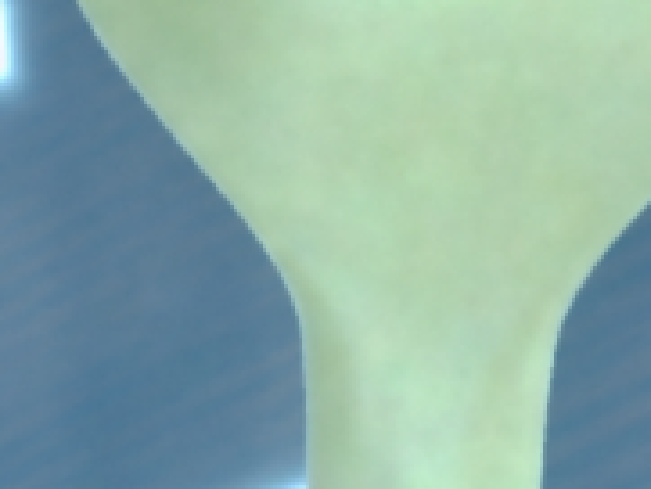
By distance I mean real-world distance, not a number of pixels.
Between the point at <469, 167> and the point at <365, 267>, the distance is 0.8cm.
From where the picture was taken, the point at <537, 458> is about 8.1cm away.
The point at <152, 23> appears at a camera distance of 6.4cm.
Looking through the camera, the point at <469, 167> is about 6.7cm away.
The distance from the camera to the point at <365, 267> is 7.2cm.
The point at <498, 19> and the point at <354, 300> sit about 1.8cm from each other.
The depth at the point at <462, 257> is 7.2cm.
